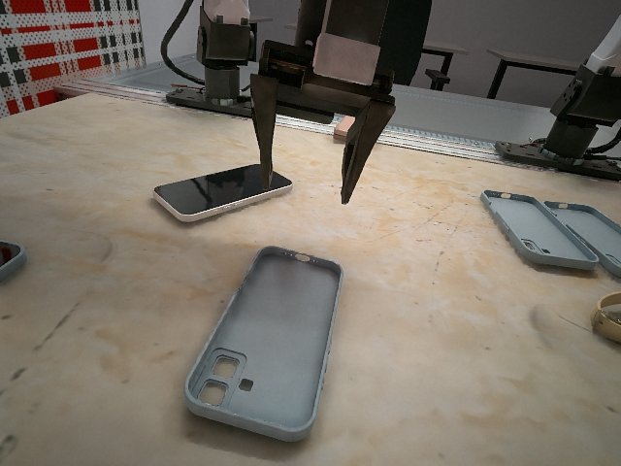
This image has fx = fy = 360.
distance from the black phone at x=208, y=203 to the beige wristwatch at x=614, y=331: 14.3 inches.
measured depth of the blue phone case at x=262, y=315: 9.9 inches.
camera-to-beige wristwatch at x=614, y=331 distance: 10.7 inches.
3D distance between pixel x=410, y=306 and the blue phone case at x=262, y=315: 4.7 inches.
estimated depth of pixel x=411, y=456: 7.4 inches.
